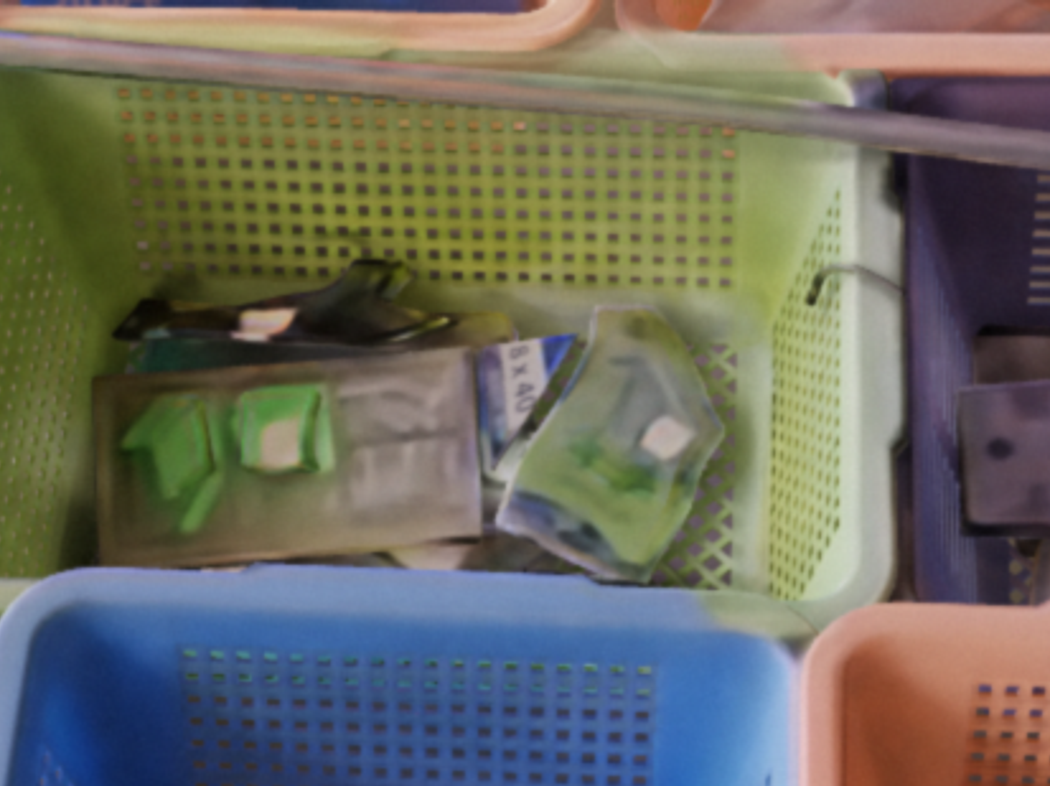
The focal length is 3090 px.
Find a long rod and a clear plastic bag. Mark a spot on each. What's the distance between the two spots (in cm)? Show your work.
Long rod: at (690, 105), depth ≈ 118.1 cm
Clear plastic bag: at (565, 482), depth ≈ 122.4 cm
Offset across the image ≈ 15.1 cm
Depth offset = 122.4 - 118.1 = 4.3 cm
Total distance = √(offset across the image² + depth offset²) = √(15.1² + 4.3²) = 15.7 cm
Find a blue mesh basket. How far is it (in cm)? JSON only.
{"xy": [67, 685], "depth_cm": 106.9}
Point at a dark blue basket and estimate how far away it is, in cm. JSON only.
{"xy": [964, 204], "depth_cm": 125.6}
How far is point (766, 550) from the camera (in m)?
1.222
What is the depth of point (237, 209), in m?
1.275
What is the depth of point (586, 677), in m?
1.080
